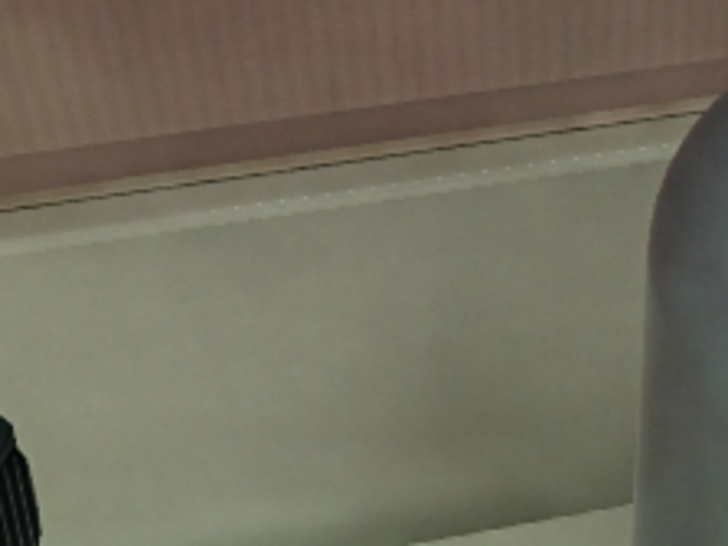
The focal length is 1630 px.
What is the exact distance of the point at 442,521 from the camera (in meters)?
0.338

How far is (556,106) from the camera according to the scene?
0.960ft

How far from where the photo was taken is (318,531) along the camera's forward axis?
13.16 inches

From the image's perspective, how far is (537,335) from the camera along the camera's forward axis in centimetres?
30.8

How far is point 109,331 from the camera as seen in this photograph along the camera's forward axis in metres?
0.294

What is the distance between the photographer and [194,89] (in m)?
0.281

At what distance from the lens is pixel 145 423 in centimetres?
30.9
